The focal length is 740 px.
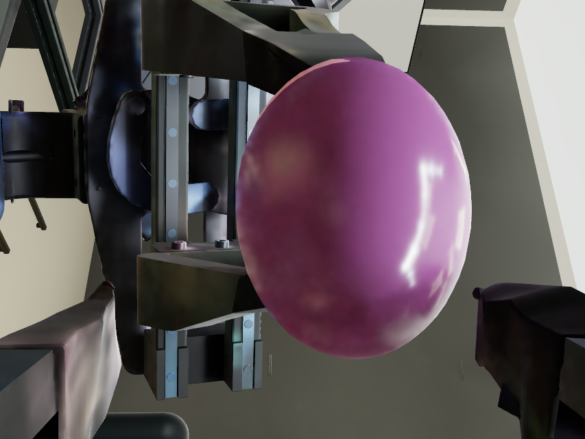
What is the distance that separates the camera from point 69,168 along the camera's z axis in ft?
0.801

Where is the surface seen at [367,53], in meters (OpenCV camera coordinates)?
(0.015, -0.034, 0.151)

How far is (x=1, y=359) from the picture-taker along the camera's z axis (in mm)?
85

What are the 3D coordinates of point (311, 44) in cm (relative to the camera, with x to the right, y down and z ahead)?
(0.4, -3.6, 15.1)

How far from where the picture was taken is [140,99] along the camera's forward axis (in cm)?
22.3

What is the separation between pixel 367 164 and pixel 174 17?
0.285ft

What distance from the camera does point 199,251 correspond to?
209mm

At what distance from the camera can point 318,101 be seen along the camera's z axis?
0.119 m

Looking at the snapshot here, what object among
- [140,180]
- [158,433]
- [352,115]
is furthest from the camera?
[158,433]

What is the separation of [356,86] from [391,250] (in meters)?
0.031

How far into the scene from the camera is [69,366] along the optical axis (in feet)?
0.302

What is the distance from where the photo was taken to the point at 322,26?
0.583ft

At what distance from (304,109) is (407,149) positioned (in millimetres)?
19

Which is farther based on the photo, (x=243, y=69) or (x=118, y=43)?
(x=118, y=43)

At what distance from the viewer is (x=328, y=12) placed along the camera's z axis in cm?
19.4

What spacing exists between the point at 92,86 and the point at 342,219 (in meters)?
0.146

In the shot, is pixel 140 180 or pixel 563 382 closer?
pixel 563 382

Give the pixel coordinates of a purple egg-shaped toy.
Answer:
[359,133]
